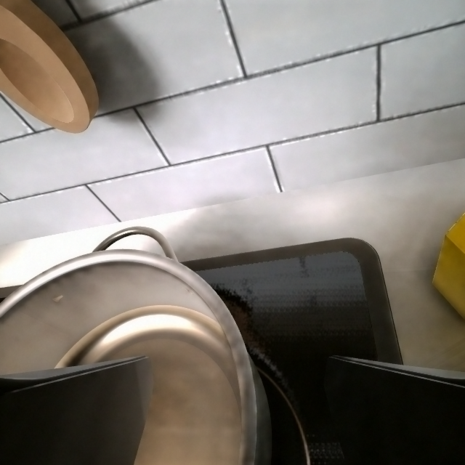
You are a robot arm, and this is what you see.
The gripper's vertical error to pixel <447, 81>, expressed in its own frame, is 71 millimeters up.
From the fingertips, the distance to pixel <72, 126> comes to 104 millimeters.
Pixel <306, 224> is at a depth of 197 millimeters.
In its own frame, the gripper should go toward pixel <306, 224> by 36 millimeters right and 2 millimeters up.
